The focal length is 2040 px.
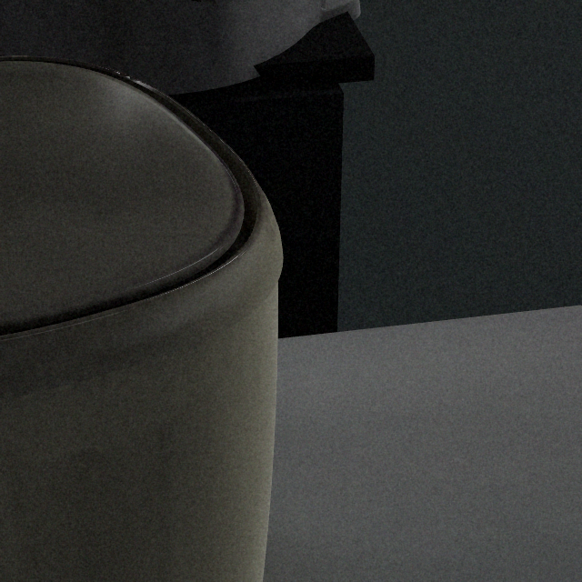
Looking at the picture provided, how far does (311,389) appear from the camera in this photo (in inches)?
25.30

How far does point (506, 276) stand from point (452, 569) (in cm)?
173.3

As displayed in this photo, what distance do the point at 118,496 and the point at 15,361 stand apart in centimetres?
4.7

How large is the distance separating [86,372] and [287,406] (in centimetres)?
20.7

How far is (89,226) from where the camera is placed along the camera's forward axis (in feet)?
1.511

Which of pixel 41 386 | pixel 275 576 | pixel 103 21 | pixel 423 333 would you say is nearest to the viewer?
pixel 41 386

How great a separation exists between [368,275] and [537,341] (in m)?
1.615

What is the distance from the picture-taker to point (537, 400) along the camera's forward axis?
0.639 meters

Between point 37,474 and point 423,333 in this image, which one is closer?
point 37,474

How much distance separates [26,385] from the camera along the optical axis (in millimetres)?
427

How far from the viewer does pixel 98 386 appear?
0.437 m

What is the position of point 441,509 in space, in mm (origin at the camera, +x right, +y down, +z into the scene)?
(43, 63, 590)

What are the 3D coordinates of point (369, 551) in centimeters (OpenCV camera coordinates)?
(2.2, 7.3, 57.3)

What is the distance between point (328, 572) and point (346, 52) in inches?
12.94

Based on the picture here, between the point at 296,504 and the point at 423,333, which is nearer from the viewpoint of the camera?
the point at 296,504

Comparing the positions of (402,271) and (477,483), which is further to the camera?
(402,271)

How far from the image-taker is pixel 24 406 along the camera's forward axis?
431mm

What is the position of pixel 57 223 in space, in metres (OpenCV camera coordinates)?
(-0.053, -0.015, 0.461)

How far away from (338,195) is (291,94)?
0.169 feet

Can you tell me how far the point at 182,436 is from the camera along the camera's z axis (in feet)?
1.498

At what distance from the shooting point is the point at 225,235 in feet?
1.511

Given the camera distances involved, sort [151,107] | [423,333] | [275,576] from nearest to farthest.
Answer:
[151,107] < [275,576] < [423,333]

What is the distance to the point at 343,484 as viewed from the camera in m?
0.600
